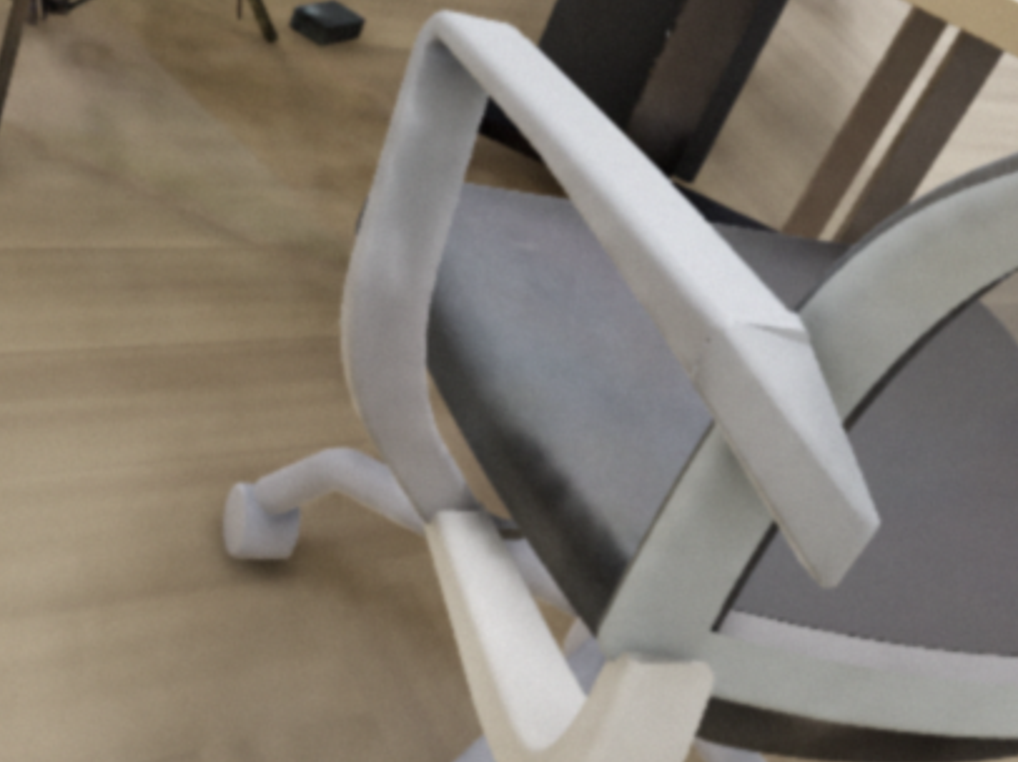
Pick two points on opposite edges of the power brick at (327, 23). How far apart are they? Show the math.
True size ≈ 9.0 cm
Edge pixels: (297, 5), (355, 39)
Apparent size = √((355 − 297)² + (39 − 5)²) = 67 px
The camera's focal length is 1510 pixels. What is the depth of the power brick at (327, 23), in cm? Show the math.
Distance from the camera = focal length × true size / apparent size = 1510 × 9.0 / 67 = 202.8 cm
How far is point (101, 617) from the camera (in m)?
1.131
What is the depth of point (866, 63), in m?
2.757
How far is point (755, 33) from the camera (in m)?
1.800
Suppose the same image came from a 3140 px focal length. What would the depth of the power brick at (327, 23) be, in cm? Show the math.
Distance from the camera = focal length × true size / apparent size = 3140 × 9.0 / 67 = 421.8 cm
